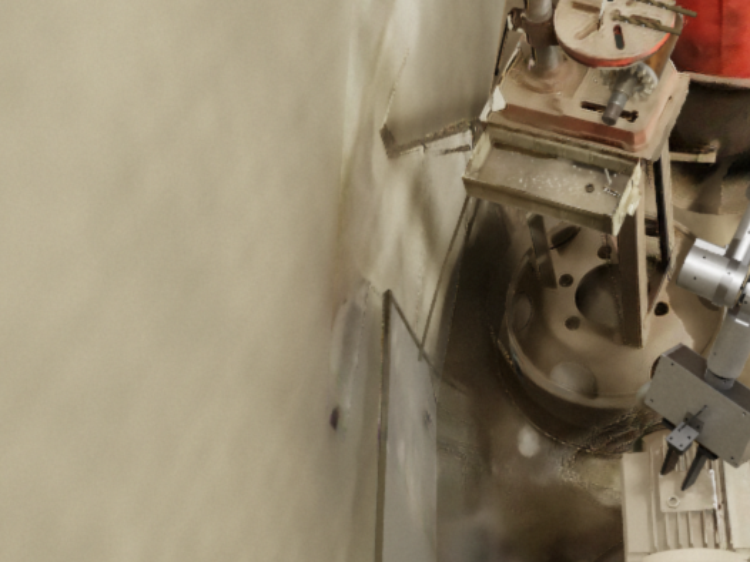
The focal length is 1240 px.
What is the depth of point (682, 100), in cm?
225.1
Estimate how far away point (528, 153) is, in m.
2.33
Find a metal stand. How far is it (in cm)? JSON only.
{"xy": [632, 254], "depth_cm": 252.8}
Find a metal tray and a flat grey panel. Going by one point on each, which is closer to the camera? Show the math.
Metal tray: at (526, 191), depth ≈ 230.8 cm
Flat grey panel: at (399, 392), depth ≈ 259.1 cm
Comparison: 230.8 < 259.1
Closer: metal tray
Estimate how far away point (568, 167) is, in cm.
231.1
